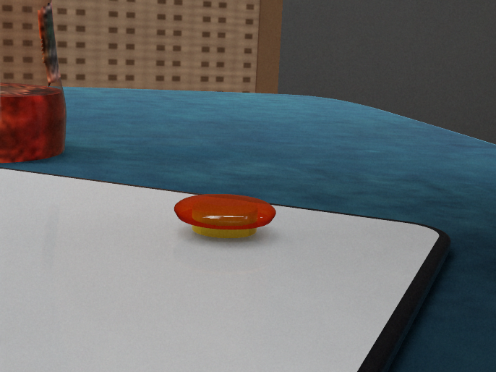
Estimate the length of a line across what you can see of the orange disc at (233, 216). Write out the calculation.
Real size ≈ 2.7 cm
Opposite edges: (177, 216), (274, 216)
Size in the image = 274 − 177 = 97 px
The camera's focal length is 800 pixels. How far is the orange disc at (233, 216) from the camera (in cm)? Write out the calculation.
Distance from the camera = focal length × real size / size in the image = 800 × 2.7 / 97 = 22.3 cm
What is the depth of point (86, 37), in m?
0.960
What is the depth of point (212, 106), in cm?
58.8
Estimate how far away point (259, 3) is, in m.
1.062
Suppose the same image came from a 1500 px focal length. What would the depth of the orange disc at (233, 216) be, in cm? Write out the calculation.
Distance from the camera = focal length × real size / size in the image = 1500 × 2.7 / 97 = 41.8 cm
